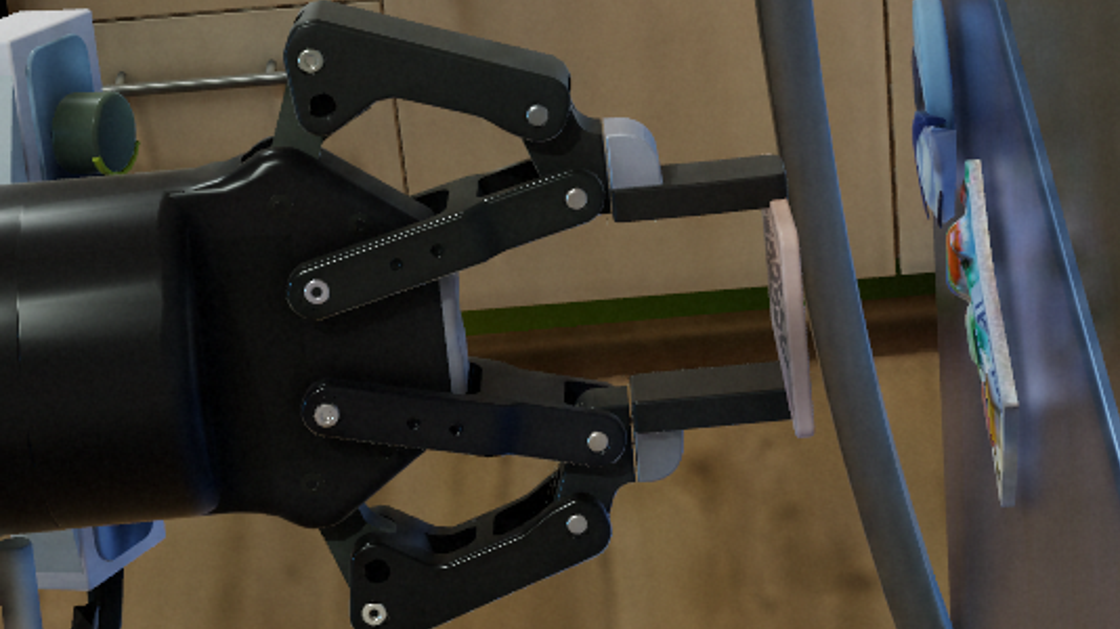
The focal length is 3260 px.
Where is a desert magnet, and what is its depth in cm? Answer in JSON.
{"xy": [789, 355], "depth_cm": 65.8}
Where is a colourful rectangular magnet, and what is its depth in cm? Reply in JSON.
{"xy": [974, 273], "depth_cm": 89.6}
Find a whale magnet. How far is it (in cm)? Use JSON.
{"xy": [932, 110], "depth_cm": 99.1}
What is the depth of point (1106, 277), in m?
0.656
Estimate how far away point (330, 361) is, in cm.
68.5
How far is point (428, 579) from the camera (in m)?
0.696
